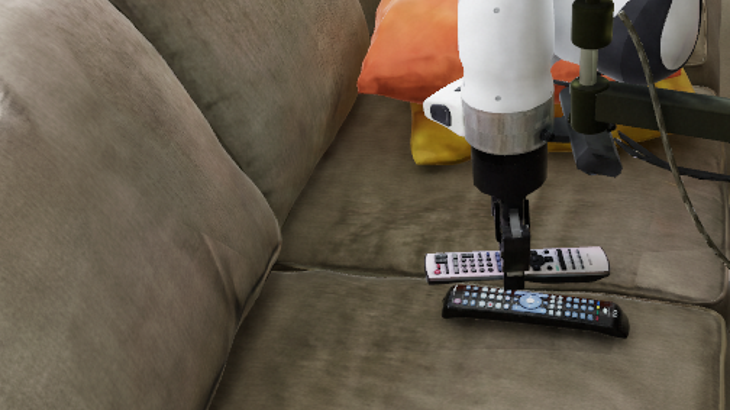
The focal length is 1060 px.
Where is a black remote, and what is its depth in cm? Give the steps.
Location: (555, 315)
Edges: (442, 299), (628, 321)
Apparent span = √((628 - 442)² + (321 - 299)²) = 187 px
Real span ≈ 21.4 cm
Distance from the camera = focal length × real span / apparent span = 1060 × 21.4 / 187 = 121.3 cm
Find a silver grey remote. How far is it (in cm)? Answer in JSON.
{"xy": [581, 264], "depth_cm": 112.1}
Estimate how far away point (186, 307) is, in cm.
109.5
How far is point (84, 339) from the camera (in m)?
0.946
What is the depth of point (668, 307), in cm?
126.1
